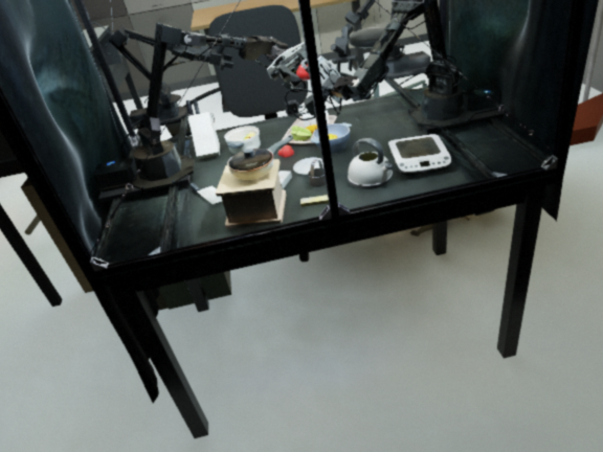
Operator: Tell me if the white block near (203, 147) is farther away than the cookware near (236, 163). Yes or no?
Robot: yes
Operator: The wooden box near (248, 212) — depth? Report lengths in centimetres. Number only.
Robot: 119.9
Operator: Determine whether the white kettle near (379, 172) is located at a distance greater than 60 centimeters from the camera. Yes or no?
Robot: yes
